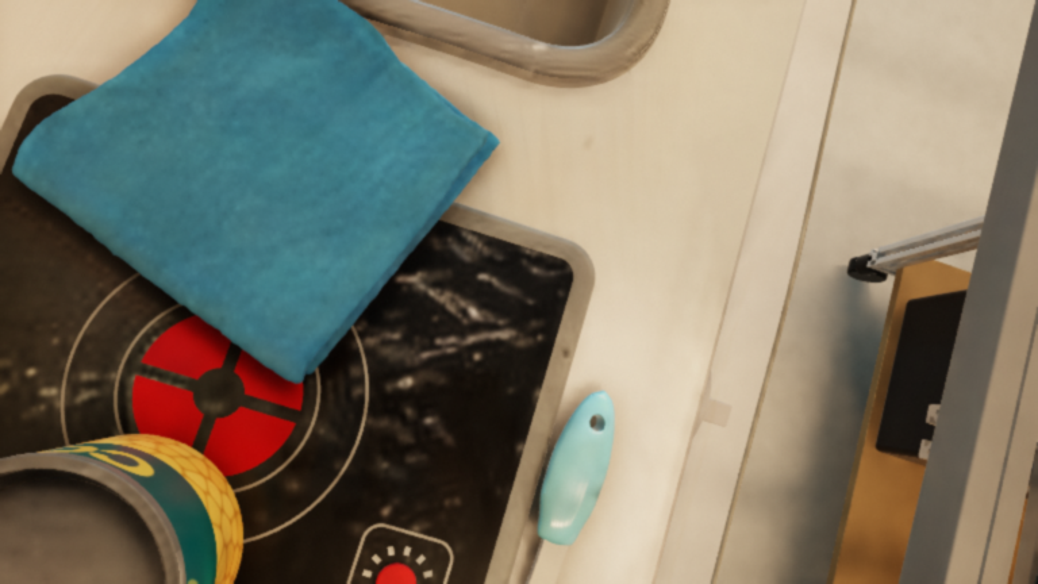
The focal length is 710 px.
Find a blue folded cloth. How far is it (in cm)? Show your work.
Position in the image: (233, 148)
Edge pixels: (149, 279), (363, 19)
Span in the image = sqrt((363 - 149)**2 + (279 - 19)**2) = 337 px
Physical span ~ 10.7 cm
Distance = focal length * physical span / span in the image = 710 * 10.7 / 337 = 22.5 cm
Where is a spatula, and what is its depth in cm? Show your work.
Position in the image: (564, 471)
Edge pixels: (543, 479), (598, 498)
Span in the image = sqrt((598 - 543)**2 + (498 - 479)**2) = 58 px
Physical span ~ 1.9 cm
Distance = focal length * physical span / span in the image = 710 * 1.9 / 58 = 23.3 cm
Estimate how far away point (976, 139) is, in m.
0.868
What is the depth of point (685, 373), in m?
0.244
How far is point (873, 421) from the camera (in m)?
0.715
